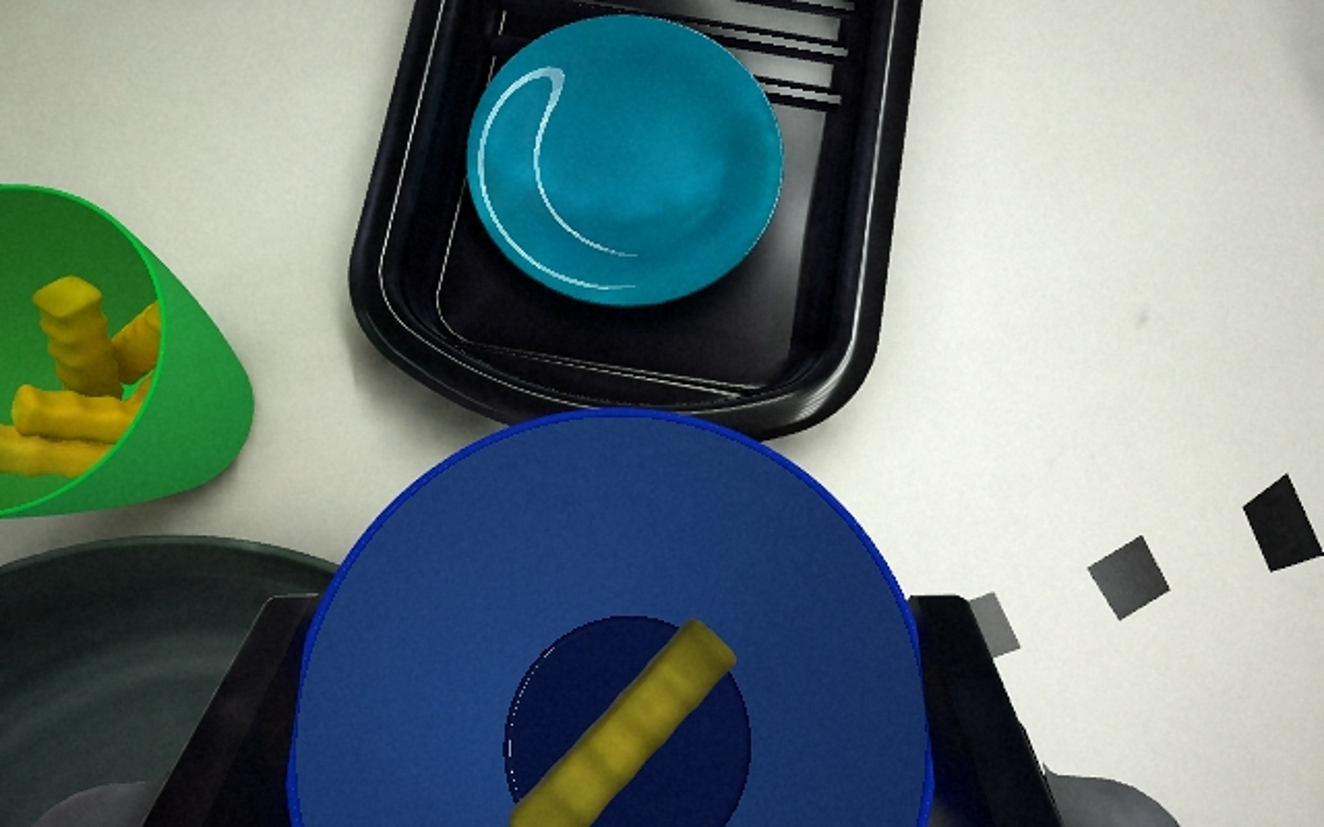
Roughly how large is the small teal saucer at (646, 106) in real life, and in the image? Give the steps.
Real size ~ 9.9 cm
Opposite edges: (517, 52), (733, 268)
Size in the image = sqrt((733 - 517)**2 + (268 - 52)**2) = 305 px
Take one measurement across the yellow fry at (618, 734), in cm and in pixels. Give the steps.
Real size ~ 1.1 cm
Opposite edges: (599, 717), (646, 760)
Size in the image = sqrt((646 - 599)**2 + (760 - 717)**2) = 64 px
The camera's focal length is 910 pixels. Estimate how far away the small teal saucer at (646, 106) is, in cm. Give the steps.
Depth = focal length * real size / size in the image = 910 * 9.9 / 305 = 29.5 cm
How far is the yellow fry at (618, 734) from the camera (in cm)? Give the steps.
Depth = focal length * real size / size in the image = 910 * 1.1 / 64 = 15.6 cm
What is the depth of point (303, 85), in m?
0.303
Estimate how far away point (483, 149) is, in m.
0.285
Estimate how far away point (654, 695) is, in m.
0.167
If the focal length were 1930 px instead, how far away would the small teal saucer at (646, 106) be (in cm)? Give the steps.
Depth = focal length * real size / size in the image = 1930 * 9.9 / 305 = 62.6 cm
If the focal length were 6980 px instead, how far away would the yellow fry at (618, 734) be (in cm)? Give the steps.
Depth = focal length * real size / size in the image = 6980 * 1.1 / 64 = 120.0 cm
